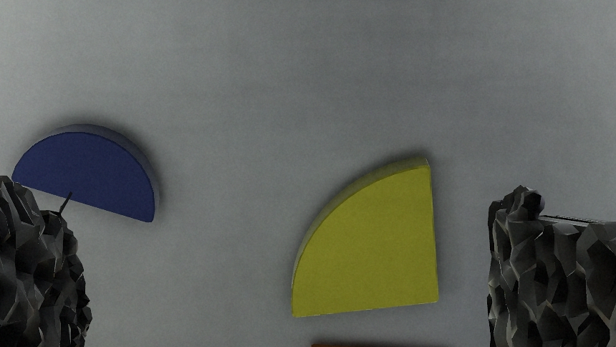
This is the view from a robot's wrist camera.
The depth of the yellow quarter circle tile located at (360, 236) is 130 millimetres.
The camera sees the blue tile located at (92, 158) at a depth of 125 millimetres.
The real-world distance between the yellow quarter circle tile located at (360, 236) and the spot at (114, 263) is approximately 44 millimetres.
